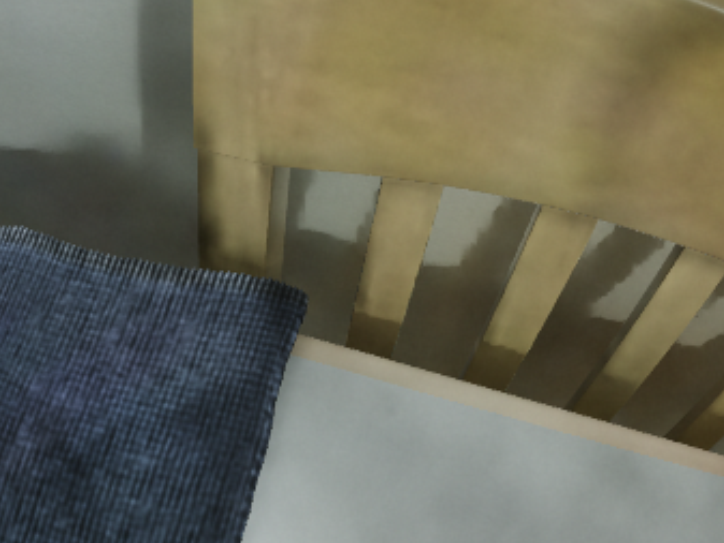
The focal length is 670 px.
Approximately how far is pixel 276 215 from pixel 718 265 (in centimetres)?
18.5

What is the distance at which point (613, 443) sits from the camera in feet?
0.820

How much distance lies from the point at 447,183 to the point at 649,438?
13.2 centimetres

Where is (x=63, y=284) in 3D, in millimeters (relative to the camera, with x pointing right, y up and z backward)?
(-124, -4, -261)

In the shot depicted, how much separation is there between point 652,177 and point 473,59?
80 mm

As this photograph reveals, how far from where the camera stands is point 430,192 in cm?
25.5

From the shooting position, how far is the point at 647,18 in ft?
0.626

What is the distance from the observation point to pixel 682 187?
0.231 meters

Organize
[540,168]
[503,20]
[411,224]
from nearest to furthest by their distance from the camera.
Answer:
[503,20] < [540,168] < [411,224]

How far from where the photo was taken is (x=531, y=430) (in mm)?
250

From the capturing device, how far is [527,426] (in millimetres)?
251

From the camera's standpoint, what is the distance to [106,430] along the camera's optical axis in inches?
9.10

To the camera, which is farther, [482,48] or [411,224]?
[411,224]

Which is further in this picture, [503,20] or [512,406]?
[512,406]

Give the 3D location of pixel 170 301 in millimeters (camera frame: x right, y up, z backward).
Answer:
(-76, -11, -261)

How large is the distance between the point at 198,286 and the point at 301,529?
10.5cm

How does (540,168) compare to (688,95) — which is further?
(540,168)

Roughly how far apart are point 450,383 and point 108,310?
0.139 metres

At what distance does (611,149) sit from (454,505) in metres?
0.140

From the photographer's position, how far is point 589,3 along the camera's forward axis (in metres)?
0.191

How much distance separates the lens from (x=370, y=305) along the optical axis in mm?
308

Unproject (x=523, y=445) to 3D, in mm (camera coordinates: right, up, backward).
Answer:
(62, -65, -246)

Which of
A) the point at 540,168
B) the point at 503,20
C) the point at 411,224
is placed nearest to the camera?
the point at 503,20
